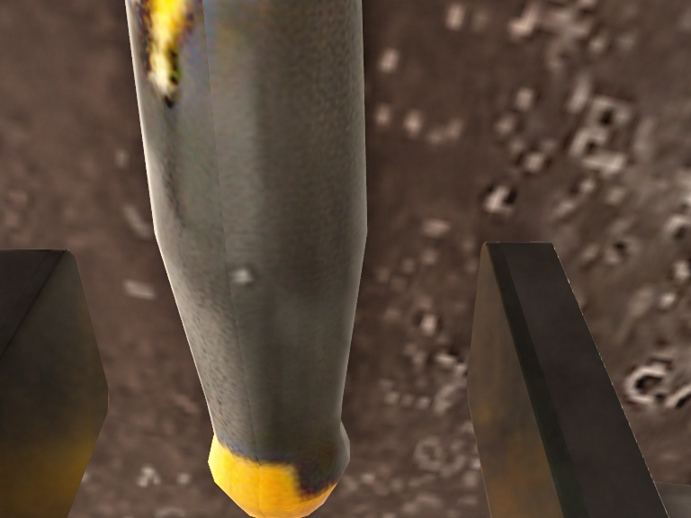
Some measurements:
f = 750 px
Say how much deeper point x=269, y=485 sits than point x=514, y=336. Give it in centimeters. Approx. 4.4 cm
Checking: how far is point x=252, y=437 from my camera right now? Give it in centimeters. Approx. 10.1 cm
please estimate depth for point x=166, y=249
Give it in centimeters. Approx. 8.8 cm
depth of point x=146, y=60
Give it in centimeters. Approx. 7.7 cm
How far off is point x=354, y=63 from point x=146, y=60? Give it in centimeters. Approx. 2.1 cm
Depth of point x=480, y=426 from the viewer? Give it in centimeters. Approx. 7.7 cm
